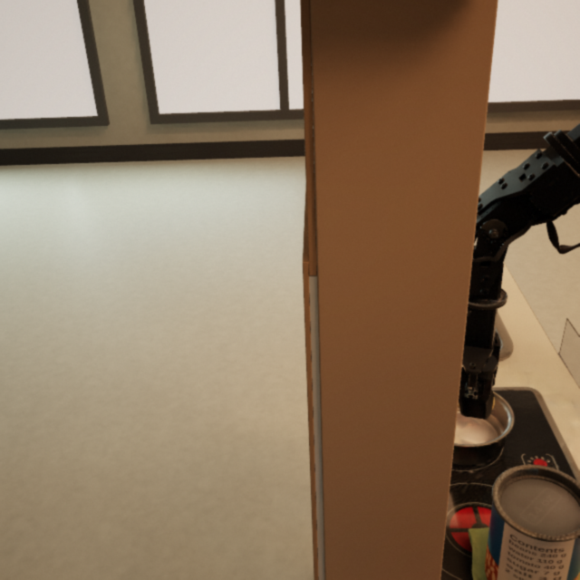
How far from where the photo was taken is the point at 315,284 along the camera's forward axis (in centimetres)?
32.5

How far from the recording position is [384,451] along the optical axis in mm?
372

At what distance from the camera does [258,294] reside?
7.718 feet

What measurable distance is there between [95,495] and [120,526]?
124 millimetres

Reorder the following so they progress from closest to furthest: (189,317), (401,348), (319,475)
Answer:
(401,348) < (319,475) < (189,317)

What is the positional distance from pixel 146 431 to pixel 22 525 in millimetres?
373

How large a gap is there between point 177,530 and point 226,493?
143mm

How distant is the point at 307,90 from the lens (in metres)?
0.281

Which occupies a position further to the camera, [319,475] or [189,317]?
[189,317]

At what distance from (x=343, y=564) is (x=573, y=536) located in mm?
149

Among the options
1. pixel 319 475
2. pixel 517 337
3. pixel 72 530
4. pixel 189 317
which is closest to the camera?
pixel 319 475

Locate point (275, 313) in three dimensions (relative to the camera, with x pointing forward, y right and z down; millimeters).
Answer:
(2232, -51, 79)

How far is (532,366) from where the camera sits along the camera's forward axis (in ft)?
2.439

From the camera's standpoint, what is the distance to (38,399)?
6.095 feet

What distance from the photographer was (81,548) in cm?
138.6

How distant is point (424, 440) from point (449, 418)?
0.021 meters

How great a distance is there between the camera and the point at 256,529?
4.631ft

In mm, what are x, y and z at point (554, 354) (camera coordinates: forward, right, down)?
(762, 309, 76)

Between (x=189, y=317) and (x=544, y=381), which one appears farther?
(x=189, y=317)

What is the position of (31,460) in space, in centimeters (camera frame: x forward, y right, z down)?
(163.3, -64.8, 42.8)

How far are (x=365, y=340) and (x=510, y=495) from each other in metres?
0.209

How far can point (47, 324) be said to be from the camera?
2227 mm

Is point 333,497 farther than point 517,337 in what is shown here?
No
